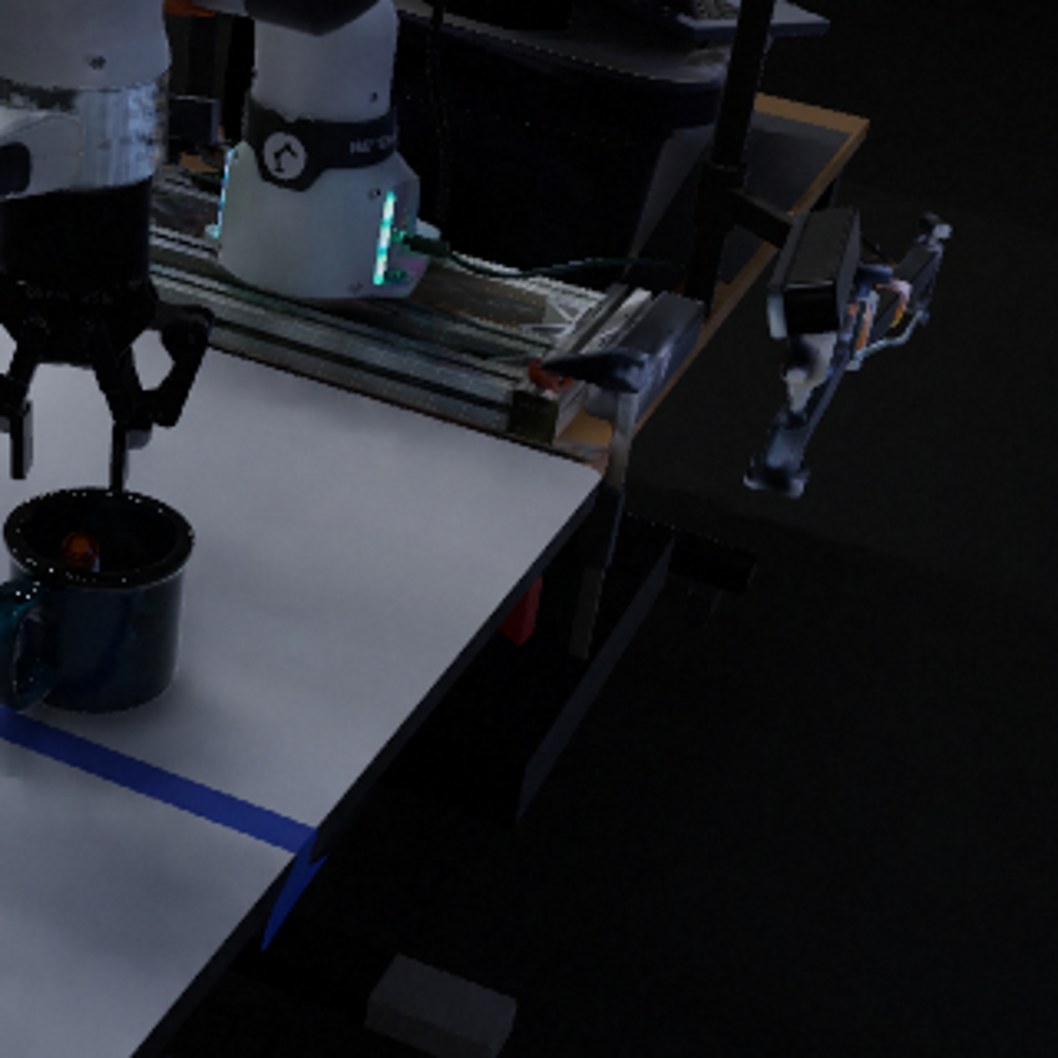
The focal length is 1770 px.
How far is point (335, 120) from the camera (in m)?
1.366
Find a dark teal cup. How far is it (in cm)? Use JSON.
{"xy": [100, 652], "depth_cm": 96.5}
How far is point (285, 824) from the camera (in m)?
0.931
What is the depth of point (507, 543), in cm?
122.7
